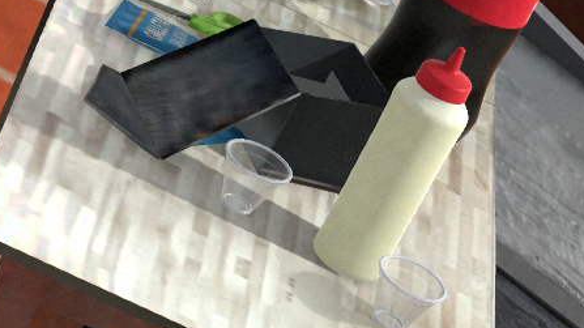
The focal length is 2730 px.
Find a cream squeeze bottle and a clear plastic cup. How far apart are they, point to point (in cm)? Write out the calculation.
Cream squeeze bottle: at (354, 241), depth ≈ 192.9 cm
Clear plastic cup: at (410, 295), depth ≈ 187.0 cm
Gap in the image plane ≈ 4.9 cm
Depth gap = 192.9 - 187.0 = 5.9 cm
Distance = √(gap in the image plane² + depth gap²) = √(4.9² + 5.9²) = 7.7 cm
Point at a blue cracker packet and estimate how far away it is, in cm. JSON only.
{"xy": [137, 21], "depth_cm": 214.2}
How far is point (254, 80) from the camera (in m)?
2.017
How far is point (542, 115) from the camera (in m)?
2.737
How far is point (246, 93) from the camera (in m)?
2.006
